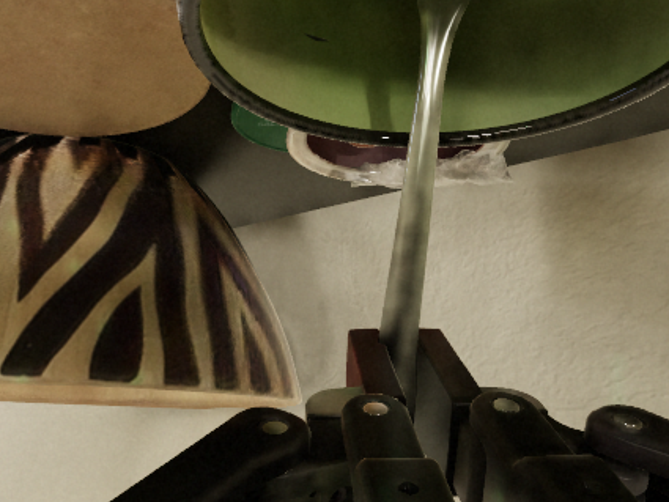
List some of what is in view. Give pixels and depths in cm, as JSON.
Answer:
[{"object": "striped wooden bowl", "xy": [73, 309], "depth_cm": 31.7}]

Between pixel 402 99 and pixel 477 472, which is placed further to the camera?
pixel 402 99

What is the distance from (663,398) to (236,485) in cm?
33.9

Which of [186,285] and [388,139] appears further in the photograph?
[186,285]

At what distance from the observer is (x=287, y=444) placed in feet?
0.365

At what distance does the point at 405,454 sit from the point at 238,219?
19.05 inches

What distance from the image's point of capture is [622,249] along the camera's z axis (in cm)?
41.2

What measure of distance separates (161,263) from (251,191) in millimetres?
166

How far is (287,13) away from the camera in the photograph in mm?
159

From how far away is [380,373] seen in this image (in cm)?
14.3

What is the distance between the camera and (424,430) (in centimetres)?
15.4

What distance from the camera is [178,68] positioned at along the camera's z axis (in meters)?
0.322

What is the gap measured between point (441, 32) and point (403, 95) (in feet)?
0.093

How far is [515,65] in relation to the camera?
0.159m

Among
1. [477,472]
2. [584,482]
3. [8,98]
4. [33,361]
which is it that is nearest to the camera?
[584,482]

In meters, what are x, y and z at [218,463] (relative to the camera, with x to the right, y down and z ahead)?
(-0.018, 0.032, 0.105)

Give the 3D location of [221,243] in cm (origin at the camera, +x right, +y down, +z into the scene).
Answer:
(-6.8, -0.5, 41.1)

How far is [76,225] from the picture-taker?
346 mm
